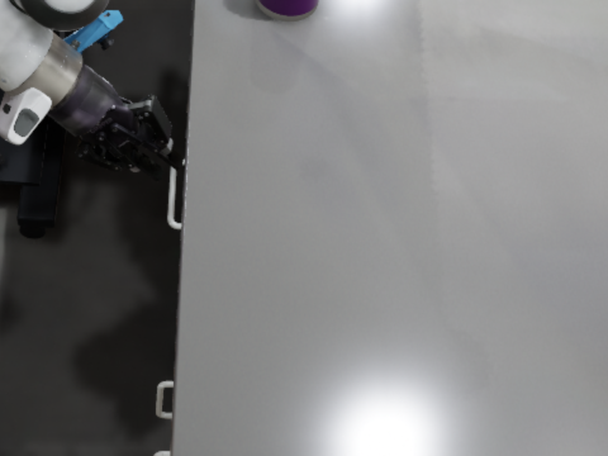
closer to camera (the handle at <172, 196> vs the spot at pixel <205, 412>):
the spot at pixel <205, 412>
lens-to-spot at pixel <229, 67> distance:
4.8 feet
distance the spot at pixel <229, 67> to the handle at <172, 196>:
0.6 feet
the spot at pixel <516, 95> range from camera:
4.9 feet
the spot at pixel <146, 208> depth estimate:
7.9 feet
